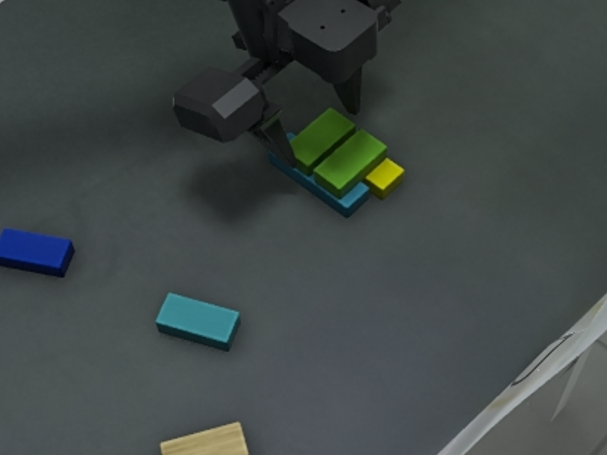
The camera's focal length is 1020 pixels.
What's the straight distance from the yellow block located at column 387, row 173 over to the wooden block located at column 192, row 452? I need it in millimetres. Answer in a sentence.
It's about 266 mm.
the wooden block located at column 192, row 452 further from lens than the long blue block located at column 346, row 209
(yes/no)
No.
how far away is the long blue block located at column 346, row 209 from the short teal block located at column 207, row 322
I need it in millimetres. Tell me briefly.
Estimated: 141 mm.
